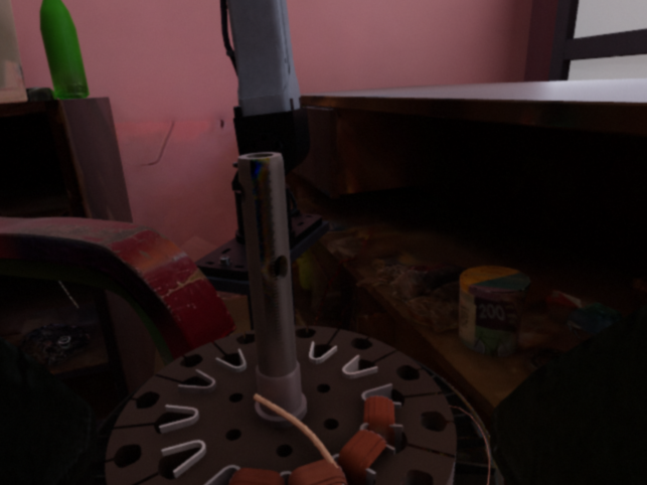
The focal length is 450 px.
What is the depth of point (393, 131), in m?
0.953
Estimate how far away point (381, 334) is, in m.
0.984
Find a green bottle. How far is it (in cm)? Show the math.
Location: (67, 42)
Endpoints: (43, 42), (77, 35)
Apparent size = √((77 - 43)² + (42 - 35)²) = 35 px
True size ≈ 7.3 cm
Distance = focal length × true size / apparent size = 450 × 7.3 / 35 = 93.9 cm
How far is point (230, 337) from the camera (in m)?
0.226
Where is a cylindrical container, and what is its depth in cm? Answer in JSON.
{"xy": [502, 332], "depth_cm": 58.3}
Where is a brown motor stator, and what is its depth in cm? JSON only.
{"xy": [282, 446], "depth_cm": 15.7}
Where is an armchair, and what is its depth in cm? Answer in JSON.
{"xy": [36, 253], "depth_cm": 34.2}
